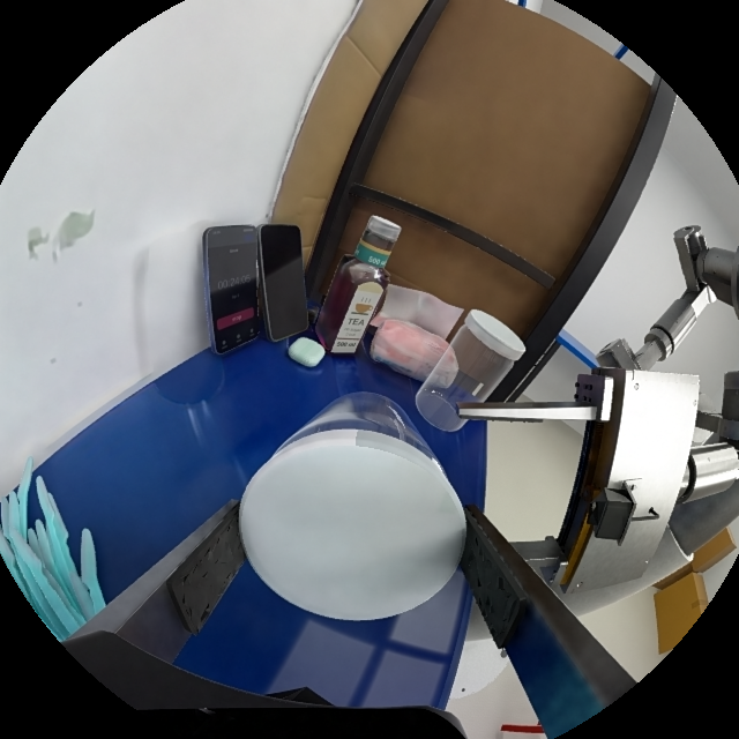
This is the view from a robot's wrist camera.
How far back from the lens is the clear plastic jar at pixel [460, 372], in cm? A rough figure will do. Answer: 33 cm
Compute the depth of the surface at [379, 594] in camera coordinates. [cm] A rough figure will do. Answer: 8 cm
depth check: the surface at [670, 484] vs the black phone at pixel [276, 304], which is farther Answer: the black phone at pixel [276, 304]
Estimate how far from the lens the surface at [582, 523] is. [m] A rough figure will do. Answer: 0.13 m
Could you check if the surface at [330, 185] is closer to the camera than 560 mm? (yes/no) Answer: yes
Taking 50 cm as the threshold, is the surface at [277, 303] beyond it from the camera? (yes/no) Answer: no
